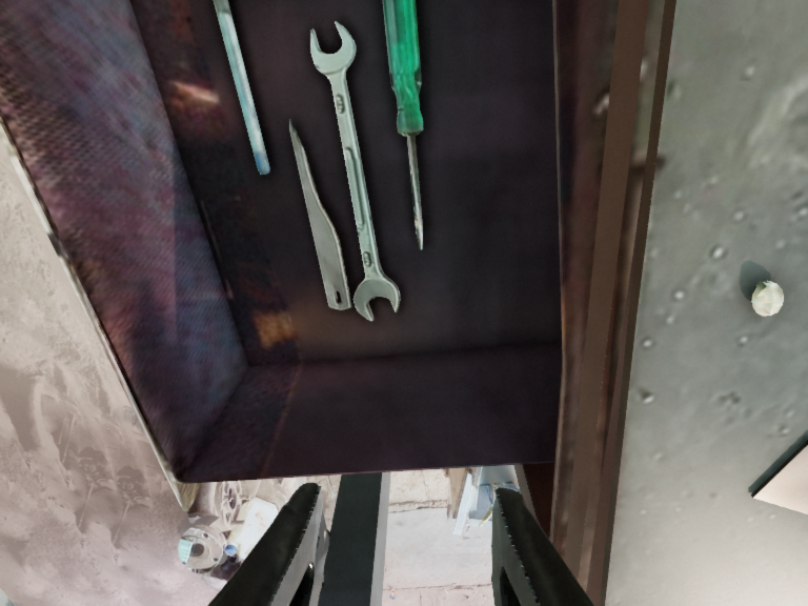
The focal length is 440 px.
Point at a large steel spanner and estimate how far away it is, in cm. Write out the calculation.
Pixel: (327, 67)
Endpoints: (333, 53), (376, 296)
Size in pixels = √((376 - 333)² + (296 - 53)²) = 247 px
Real size ≈ 16.9 cm
Depth = focal length · real size / size in pixels = 440 · 16.9 / 247 = 30.1 cm
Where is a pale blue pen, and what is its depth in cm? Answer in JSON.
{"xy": [245, 101], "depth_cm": 28.7}
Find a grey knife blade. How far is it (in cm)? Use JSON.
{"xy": [335, 262], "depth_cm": 33.6}
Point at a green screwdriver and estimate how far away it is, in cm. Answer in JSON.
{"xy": [396, 33], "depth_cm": 25.9}
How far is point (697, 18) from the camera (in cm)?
9.2
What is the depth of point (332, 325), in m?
0.373
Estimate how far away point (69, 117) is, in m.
0.219
